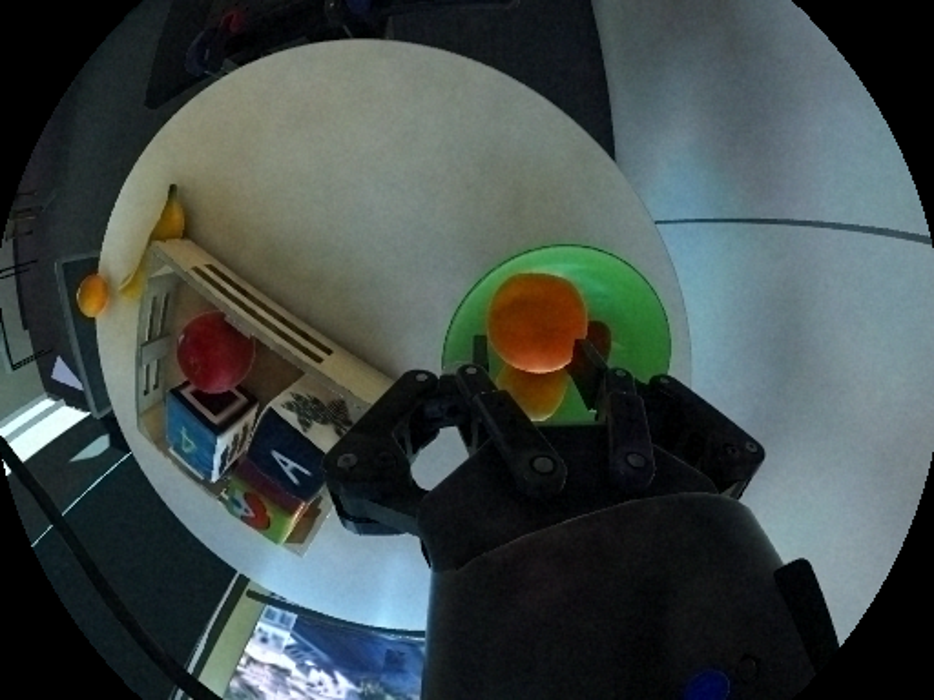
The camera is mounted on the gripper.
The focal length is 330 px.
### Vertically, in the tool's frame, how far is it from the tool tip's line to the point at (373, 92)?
I'd say 18.4 cm up.

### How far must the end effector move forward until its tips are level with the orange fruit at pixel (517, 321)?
Something like 2.8 cm.

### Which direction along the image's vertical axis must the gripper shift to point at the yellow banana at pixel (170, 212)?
Go up.

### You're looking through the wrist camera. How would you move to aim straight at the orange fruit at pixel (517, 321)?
Roughly 0.4 cm left and 0.7 cm up.

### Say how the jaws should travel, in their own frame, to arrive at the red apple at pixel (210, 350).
Move the gripper 24.8 cm left, 1.8 cm down and 3.5 cm forward.

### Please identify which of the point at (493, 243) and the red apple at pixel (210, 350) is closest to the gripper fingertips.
The point at (493, 243) is the nearer one.

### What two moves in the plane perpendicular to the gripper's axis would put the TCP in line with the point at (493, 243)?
To center the point at (493, 243) on the tool axis, the gripper moves 1.5 cm left and 4.4 cm up.

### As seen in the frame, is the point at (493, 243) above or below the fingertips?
The point at (493, 243) appears above the fingertips in the frame.

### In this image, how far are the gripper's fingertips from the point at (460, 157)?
It's 17.2 cm.

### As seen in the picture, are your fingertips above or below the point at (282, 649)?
In the picture, the fingertips are above the point at (282, 649).

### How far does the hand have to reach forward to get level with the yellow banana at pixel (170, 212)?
Looks like 9.8 cm.

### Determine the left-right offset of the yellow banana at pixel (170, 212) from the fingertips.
Close to 34.5 cm left.

